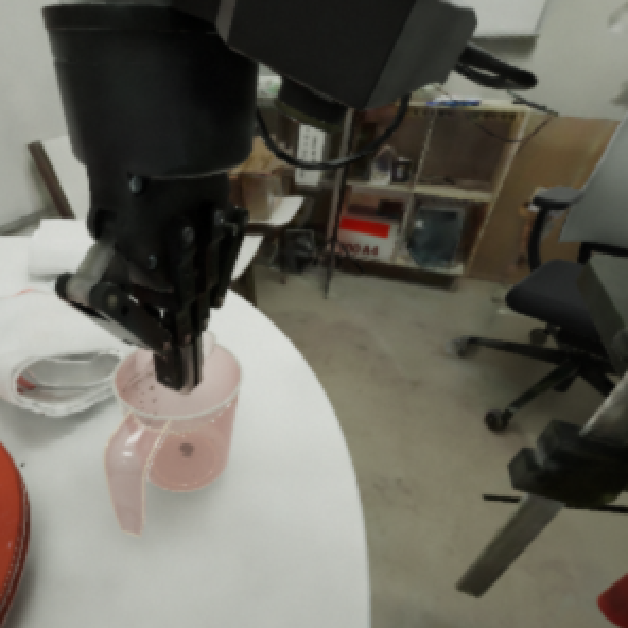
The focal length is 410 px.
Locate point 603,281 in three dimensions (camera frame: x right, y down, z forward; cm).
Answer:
(19.4, -1.1, 35.5)

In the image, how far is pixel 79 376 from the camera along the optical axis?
0.301 metres

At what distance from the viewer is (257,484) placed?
0.898 feet

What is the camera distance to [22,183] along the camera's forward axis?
1.094 meters

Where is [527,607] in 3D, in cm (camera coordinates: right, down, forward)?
(45.7, 69.3, 94.5)

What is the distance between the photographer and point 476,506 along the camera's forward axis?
1.172 metres

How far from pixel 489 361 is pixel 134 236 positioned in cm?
184.2

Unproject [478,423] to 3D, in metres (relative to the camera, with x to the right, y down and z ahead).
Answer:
(0.507, 0.414, 1.481)

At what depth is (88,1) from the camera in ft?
0.423

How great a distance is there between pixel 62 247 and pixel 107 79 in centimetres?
46.0

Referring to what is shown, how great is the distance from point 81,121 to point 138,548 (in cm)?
22.9

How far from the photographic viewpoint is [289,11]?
0.092m

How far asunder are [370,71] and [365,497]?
1190 millimetres

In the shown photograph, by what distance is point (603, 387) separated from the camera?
1.532 m

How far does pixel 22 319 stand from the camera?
0.983 ft

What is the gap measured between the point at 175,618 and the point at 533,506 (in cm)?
22.9

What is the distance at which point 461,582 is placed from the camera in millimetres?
321
